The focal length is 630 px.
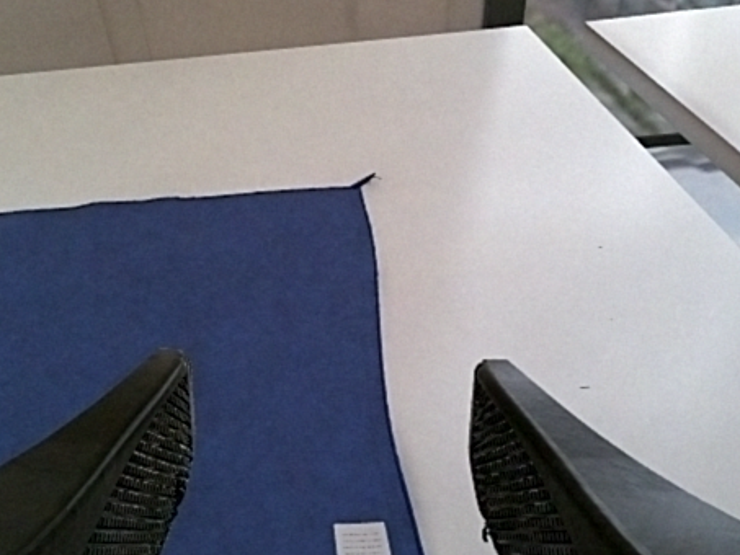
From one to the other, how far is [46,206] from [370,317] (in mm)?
276

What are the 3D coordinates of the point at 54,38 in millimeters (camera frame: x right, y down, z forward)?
(-524, -397, 948)

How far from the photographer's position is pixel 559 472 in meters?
0.085

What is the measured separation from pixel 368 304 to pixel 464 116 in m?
0.242

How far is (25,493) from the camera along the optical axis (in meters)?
0.071

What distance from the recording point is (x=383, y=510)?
0.296m

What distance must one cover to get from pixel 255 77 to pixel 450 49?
20.9 centimetres

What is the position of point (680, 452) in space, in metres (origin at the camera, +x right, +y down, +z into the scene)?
(0.140, 0.077, 0.320)

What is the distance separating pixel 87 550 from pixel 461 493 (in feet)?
0.813

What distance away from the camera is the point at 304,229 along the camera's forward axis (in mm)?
439

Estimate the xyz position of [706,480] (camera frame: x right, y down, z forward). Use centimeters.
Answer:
(14.5, 8.6, 31.0)

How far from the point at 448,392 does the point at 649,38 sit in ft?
1.665

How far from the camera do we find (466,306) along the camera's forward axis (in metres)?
0.386

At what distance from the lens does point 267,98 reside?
1.918 ft

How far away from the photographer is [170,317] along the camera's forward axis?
379mm

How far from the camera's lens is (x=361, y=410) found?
334mm

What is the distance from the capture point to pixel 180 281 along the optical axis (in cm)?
40.0
